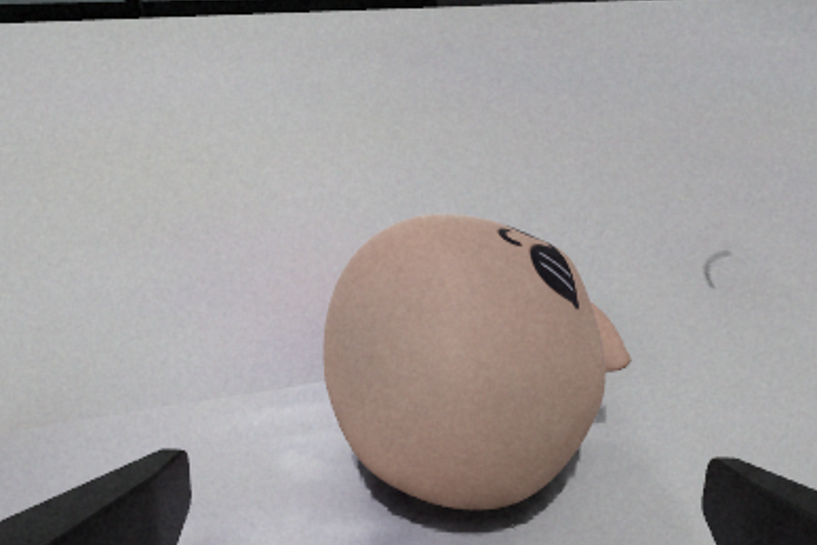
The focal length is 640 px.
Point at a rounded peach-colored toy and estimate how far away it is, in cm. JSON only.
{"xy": [436, 388], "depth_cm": 14.9}
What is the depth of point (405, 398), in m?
0.153
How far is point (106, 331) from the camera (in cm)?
25.7
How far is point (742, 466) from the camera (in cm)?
10.1
